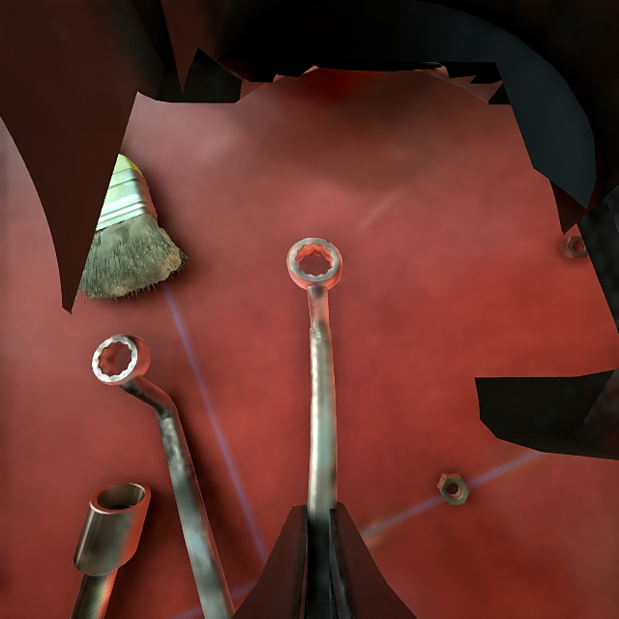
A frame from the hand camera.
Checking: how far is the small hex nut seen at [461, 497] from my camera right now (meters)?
0.110 meters
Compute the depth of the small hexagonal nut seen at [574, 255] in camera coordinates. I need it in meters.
0.122 meters
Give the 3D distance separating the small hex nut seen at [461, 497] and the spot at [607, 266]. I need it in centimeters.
13.0 centimeters
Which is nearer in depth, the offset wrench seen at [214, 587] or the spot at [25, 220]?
The offset wrench seen at [214, 587]
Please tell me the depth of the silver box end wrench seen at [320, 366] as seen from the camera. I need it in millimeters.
93 millimeters
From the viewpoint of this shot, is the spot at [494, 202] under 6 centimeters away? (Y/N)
N
